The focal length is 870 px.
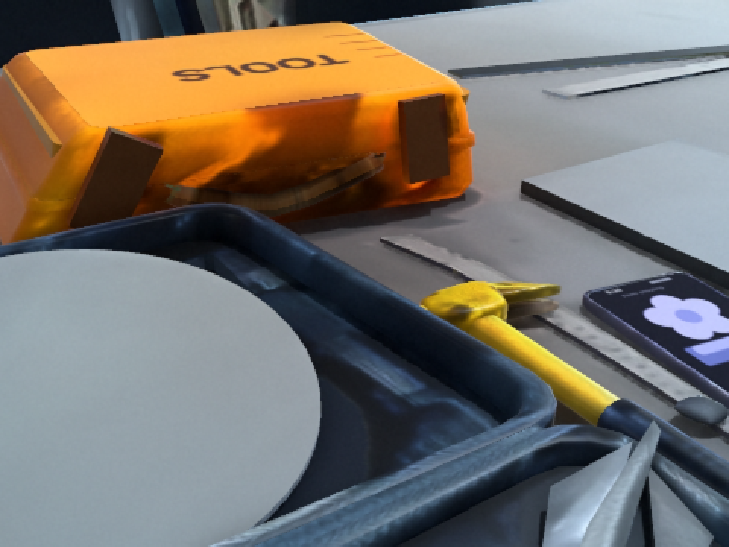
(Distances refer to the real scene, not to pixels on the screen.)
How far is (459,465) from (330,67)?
0.448 meters

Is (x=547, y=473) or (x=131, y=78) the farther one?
(x=131, y=78)

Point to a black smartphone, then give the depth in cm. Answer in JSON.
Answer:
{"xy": [725, 330], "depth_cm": 54.6}

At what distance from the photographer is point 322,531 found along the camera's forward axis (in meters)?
0.332

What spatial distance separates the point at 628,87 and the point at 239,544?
871mm

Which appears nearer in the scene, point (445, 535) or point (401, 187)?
point (445, 535)

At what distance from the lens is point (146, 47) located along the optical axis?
77.4cm

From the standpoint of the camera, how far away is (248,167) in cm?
64.1

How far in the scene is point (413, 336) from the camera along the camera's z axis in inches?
18.67

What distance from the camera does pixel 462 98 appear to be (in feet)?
2.319

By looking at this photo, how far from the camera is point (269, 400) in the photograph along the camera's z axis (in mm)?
416

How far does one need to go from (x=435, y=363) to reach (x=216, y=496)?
150mm

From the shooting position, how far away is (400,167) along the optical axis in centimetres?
70.1

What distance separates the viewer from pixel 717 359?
0.517 m

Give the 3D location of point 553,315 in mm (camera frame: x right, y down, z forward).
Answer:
(123, 27, 568)

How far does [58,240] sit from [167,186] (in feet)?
0.323

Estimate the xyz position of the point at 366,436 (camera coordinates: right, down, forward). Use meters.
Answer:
(0.001, 0.077, 0.412)

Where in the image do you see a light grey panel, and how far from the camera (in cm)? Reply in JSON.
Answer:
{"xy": [696, 219], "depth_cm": 68.5}

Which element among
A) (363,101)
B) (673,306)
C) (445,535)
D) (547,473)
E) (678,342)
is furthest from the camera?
(363,101)
